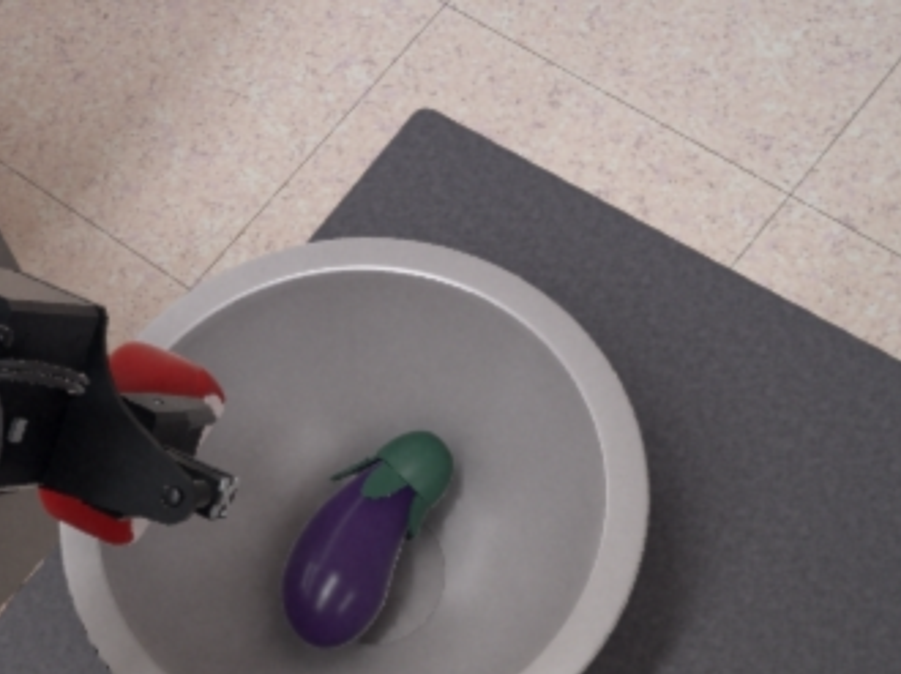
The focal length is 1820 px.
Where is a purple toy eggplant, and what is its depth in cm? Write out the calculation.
Pixel: (350, 549)
Endpoints: (301, 640), (416, 431)
Size in pixels = sqrt((416 - 301)**2 + (640 - 431)**2) = 239 px
Actual size ~ 7.6 cm
Distance from the camera = focal length * actual size / size in pixels = 1820 * 7.6 / 239 = 57.9 cm
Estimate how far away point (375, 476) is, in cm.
56.8
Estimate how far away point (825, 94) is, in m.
1.308
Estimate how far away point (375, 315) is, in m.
0.570
